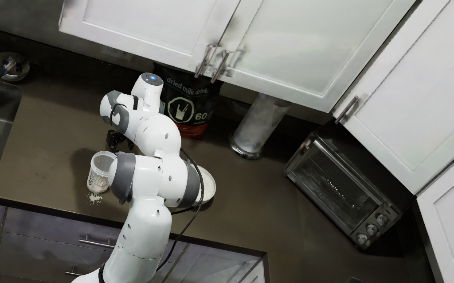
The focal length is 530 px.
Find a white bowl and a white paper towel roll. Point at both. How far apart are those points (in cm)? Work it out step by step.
White bowl: at (208, 173), depth ≈ 194.9 cm
White paper towel roll: at (257, 126), depth ≈ 206.9 cm
Difference across the image ≈ 25.5 cm
Depth difference = 206.9 - 194.9 = 12.0 cm
Total distance = sqrt(difference across the image^2 + depth difference^2) = sqrt(25.5^2 + 12.0^2) = 28.2 cm
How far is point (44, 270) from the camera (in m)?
1.98
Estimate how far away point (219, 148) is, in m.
2.15
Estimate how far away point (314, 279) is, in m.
1.92
